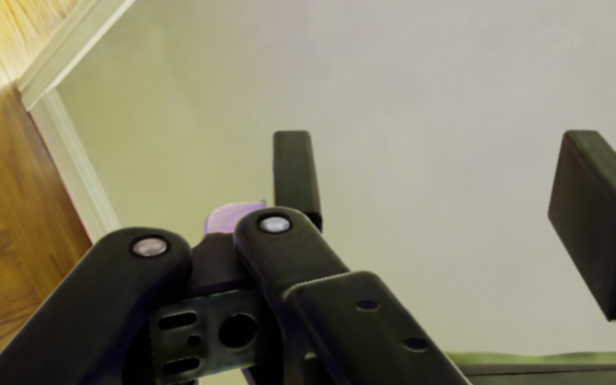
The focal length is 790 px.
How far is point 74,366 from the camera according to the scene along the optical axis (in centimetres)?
9.0

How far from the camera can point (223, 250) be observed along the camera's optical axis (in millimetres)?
122

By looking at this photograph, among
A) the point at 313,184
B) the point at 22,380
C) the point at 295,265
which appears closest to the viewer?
the point at 22,380

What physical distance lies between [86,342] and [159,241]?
2.3 cm

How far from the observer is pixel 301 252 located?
11.1cm

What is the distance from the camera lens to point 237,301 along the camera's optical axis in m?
0.11

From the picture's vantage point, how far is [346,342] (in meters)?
0.09

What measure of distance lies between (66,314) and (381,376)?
4.1 cm

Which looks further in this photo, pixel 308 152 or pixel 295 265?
pixel 308 152

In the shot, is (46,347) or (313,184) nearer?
(46,347)

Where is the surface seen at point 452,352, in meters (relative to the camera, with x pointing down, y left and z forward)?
(0.020, -0.018, 0.098)

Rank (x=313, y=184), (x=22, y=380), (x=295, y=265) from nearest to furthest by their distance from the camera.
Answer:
(x=22, y=380) → (x=295, y=265) → (x=313, y=184)

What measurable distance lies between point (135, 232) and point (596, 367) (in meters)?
0.07

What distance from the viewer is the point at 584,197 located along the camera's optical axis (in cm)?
14.8

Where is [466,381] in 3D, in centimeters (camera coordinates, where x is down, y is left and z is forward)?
(2.0, -1.6, 8.2)

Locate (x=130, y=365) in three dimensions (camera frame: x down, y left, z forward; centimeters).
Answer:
(2.5, 2.6, 11.6)

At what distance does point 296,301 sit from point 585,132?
89mm

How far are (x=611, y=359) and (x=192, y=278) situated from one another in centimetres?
5.7

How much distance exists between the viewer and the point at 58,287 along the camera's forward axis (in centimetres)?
10.3

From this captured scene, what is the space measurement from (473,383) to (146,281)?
0.04m

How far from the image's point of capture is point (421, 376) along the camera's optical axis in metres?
0.08

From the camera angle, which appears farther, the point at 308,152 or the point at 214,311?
the point at 308,152

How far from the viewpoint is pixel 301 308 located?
3.72 inches
